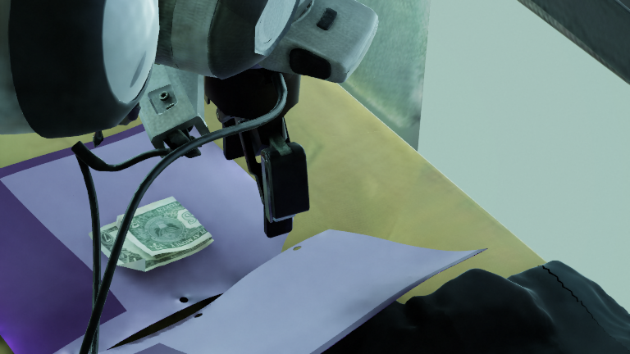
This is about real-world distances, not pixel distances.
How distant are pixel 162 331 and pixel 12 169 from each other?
237 millimetres

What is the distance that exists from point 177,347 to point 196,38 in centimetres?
38.9

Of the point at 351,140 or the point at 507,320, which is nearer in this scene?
the point at 507,320

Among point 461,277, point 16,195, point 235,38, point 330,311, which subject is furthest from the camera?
point 16,195

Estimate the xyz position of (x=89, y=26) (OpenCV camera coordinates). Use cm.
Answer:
(-9.8, -6.6, 87.8)

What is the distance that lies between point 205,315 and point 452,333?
204mm

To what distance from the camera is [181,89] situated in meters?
1.397

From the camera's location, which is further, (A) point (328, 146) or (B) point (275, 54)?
(A) point (328, 146)

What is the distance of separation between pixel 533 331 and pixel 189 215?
31.5cm

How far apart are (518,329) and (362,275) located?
13.7 cm

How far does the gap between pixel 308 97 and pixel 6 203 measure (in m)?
0.318

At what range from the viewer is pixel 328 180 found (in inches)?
70.90

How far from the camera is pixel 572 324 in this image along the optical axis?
1.642 m

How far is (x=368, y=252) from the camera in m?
1.628

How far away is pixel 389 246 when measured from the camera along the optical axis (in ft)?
5.330

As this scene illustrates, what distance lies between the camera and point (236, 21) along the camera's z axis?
4.183ft

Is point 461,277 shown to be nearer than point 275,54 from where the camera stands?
No

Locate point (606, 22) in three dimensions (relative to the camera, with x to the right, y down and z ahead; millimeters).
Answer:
(237, -126, 1632)

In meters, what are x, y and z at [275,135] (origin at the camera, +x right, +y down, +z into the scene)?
(-0.029, -0.030, 1.471)

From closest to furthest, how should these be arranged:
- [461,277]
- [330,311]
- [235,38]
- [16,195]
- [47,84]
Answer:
[47,84]
[235,38]
[330,311]
[461,277]
[16,195]

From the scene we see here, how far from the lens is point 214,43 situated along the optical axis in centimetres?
127.6

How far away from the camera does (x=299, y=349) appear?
1.472 meters

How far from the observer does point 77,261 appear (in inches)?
66.17
